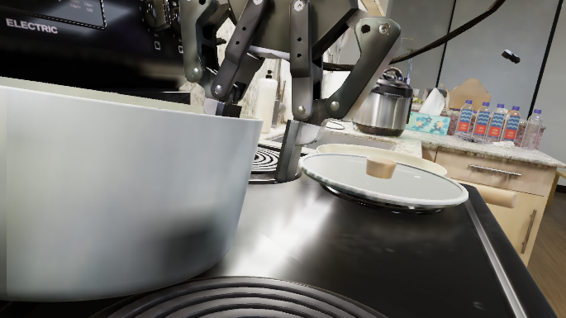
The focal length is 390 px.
> Estimate how far from the lens the tissue box near <421, 120> is. Reply in plain English.
The distance between the lens and the tissue box near <421, 120> is 81.6 in.
> Estimate how far from the lens the soap bottle near <266, 84> is. Reply in plain English.
The distance between the lens and the soap bottle near <266, 84> is 50.3 in.
> Estimate how far from the lens the range knob near <153, 6> is. Reply in plain English.
The distance between the lens and the range knob near <153, 6> is 25.2 in.
> Estimate how far from the lens the pot lid near <411, 181> is. Reply in plain English.
The distance between the lens and the pot lid near <411, 181> is 22.8 in.
> Estimate how far from the lens the white pot near <40, 172> is. Reply in plain English.
The distance between the lens and the white pot near <40, 172> is 6.8 in.
> Estimate how far from the lens point <425, 215> is. Reply in plain English.
The distance between the lens and point <425, 215> is 19.7 in.
> Compare the depth of point <220, 203> and point <27, 147>. Which is farther? Reply in plain English.
Of point <220, 203> and point <27, 147>, the one sitting further away is point <220, 203>.
> What's the range from the camera to point <110, 268>? Reply in plain English.
Relative to the camera, point <110, 268> sits at a depth of 7.7 in.
